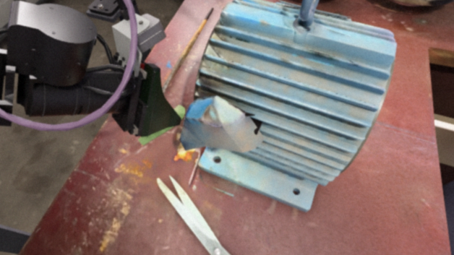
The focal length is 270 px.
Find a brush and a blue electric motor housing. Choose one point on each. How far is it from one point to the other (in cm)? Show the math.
Brush: at (170, 77), depth ≈ 53.9 cm
Blue electric motor housing: at (309, 74), depth ≈ 27.4 cm
Difference across the image ≈ 18.5 cm
Depth difference = 53.9 - 27.4 = 26.5 cm
Straight-line distance = √(difference across the image² + depth difference²) = √(18.5² + 26.5²) = 32.3 cm
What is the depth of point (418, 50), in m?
0.57
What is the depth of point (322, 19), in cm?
30.5
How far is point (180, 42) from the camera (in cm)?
60.9
